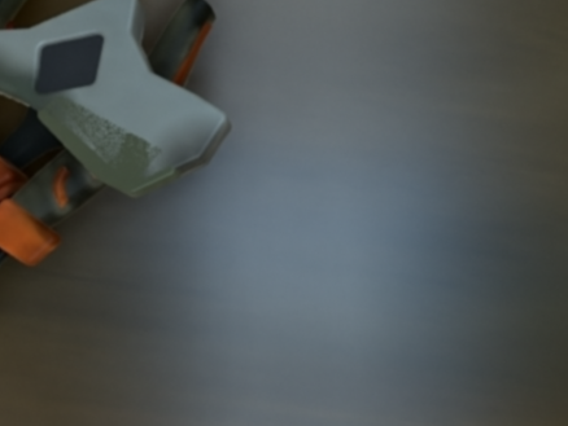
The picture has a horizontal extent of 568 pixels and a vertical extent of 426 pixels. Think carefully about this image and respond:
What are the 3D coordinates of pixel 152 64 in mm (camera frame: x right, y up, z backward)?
(-40, 45, -235)

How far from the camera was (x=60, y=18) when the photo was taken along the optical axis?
22.2cm

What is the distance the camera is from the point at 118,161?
0.712 feet

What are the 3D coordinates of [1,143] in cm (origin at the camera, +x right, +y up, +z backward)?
(-9.2, 2.3, -25.1)

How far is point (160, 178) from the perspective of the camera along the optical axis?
216 mm

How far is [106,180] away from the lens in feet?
0.711

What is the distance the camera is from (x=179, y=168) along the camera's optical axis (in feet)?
0.715

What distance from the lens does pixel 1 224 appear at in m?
0.230

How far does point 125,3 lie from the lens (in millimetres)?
222

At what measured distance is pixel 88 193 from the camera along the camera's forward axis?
0.237 metres

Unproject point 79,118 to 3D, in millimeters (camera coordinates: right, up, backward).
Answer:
(-58, 27, -219)

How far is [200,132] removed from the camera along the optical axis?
217mm
